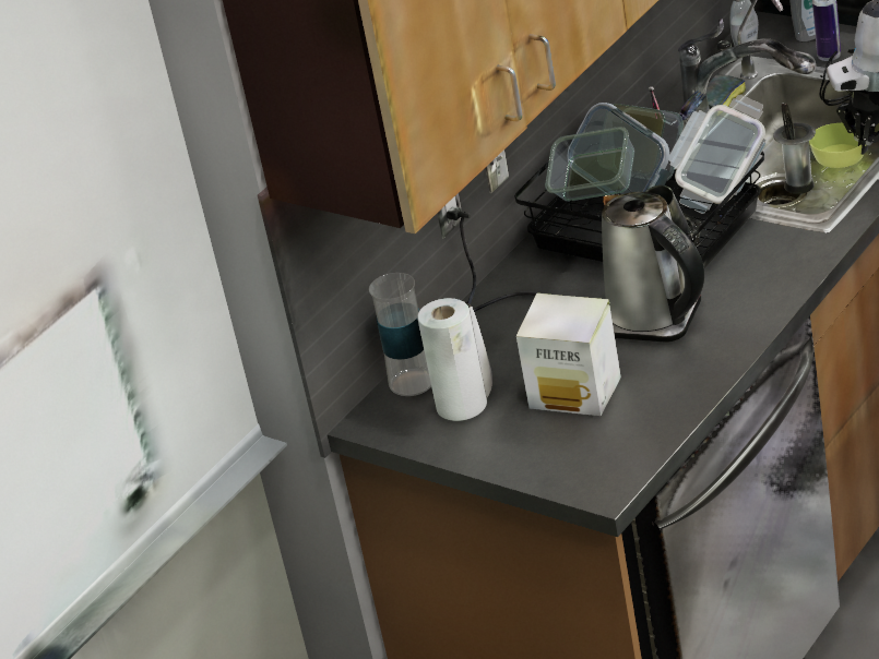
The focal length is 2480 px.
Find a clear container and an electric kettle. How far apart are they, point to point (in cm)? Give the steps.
Clear container: pixel (603, 155), depth ≈ 483.2 cm
Electric kettle: pixel (668, 279), depth ≈ 445.2 cm
Gap in the image plane ≈ 25.8 cm
Depth gap = 483.2 - 445.2 = 38.0 cm
Straight-line distance = √(gap in the image plane² + depth gap²) = √(25.8² + 38.0²) = 45.9 cm
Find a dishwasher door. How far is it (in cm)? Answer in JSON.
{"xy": [703, 548], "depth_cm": 438.6}
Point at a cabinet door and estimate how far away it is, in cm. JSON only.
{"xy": [589, 8], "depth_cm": 431.1}
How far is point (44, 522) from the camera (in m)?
4.12
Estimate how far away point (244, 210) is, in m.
4.23
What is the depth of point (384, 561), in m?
4.61
